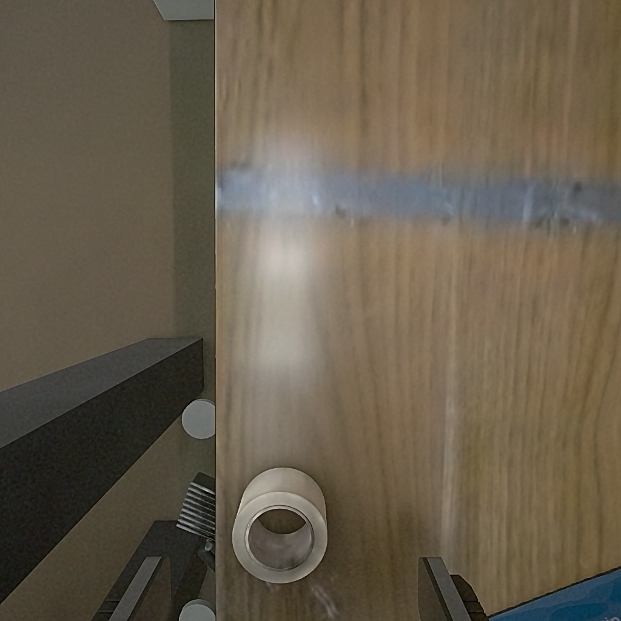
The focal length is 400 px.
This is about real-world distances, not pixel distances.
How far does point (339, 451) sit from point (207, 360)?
36.29 inches

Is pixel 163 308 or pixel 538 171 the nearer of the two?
pixel 538 171

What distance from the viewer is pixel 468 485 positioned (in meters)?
0.190

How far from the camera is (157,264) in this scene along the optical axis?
3.422 ft

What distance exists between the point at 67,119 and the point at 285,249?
1124 millimetres

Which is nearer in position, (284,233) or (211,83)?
(284,233)

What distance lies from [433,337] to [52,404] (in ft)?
1.602

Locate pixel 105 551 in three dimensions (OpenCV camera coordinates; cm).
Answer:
(-56.1, 65.9, 110.1)

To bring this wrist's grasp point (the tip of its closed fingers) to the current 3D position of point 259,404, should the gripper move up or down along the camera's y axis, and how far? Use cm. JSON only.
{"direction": "up", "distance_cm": 4.9}

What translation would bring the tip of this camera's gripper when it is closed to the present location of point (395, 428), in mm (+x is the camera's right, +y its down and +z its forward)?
(45, -38, 43)

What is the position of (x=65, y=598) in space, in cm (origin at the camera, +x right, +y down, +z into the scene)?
(-67.5, 79.5, 111.1)

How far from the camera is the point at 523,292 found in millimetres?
183

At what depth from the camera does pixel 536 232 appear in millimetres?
181

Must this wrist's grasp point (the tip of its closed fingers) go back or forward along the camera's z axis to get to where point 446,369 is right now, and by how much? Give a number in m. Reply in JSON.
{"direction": "forward", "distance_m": 0.041}

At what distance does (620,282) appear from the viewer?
18.3cm

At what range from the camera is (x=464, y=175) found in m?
0.179

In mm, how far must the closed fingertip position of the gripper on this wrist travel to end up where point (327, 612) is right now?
74

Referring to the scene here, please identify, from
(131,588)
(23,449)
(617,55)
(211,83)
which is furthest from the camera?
(211,83)

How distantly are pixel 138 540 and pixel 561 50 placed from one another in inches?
51.90

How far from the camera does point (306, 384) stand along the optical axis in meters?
0.186

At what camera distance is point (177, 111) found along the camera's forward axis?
39.95 inches

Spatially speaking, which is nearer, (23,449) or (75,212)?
(23,449)

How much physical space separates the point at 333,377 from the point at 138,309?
981 mm

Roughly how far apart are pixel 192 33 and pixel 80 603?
1538mm

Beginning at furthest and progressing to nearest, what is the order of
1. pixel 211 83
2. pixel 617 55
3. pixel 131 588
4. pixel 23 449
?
pixel 211 83 → pixel 23 449 → pixel 617 55 → pixel 131 588

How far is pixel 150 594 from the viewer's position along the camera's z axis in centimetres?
12.2

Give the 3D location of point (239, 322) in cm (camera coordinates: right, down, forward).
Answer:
(-3.2, 0.5, 18.4)
